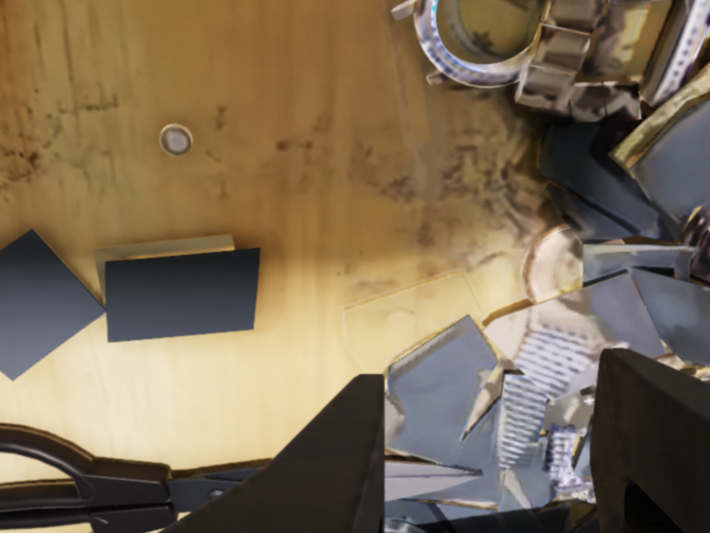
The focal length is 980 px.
the black handled scissors located at <135, 494> depth value: 32 cm
the spot at pixel <138, 486> distance to camera: 31 cm
the spot at pixel <598, 302> distance from viewpoint: 27 cm
the spot at pixel <18, 373> distance from viewpoint: 30 cm
camera range gap the spot at pixel <635, 124> over the spot at pixel <381, 376>: 15 cm
measured depth of the spot at pixel <540, 299>: 28 cm
dist the spot at pixel <635, 124> to the black handled scissors located at <135, 494>: 19 cm
